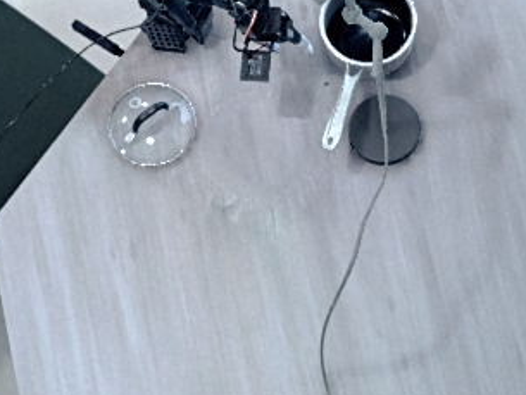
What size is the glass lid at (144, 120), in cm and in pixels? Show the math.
Physical size ≈ 14.5 cm
Endpoints: (113, 105), (191, 144)
Size in the image = √((191 − 113)² + (144 − 105)²) = 87 px
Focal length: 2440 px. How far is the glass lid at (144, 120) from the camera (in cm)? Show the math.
Distance = focal length × physical size ÷ size in the image = 2440 × 14.5 ÷ 87 = 406.7 cm
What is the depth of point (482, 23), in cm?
400.2
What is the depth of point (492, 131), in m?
3.934
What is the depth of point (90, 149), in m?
3.980
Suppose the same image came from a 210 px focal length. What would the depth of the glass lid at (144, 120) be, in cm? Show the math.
Distance = focal length × physical size ÷ size in the image = 210 × 14.5 ÷ 87 = 35.0 cm
